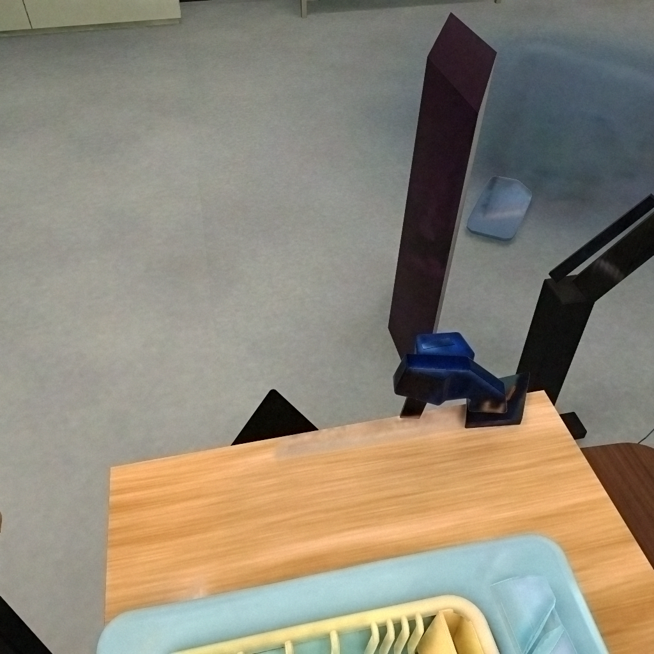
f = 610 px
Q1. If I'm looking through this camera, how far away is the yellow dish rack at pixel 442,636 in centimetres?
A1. About 32.8 cm.

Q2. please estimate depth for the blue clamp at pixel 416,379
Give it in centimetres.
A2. It's 49.5 cm away.

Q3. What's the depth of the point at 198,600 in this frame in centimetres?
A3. Roughly 34.5 cm from the viewpoint.

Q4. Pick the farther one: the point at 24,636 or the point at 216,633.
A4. The point at 24,636, by depth.

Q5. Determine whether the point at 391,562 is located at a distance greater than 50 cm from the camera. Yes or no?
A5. no

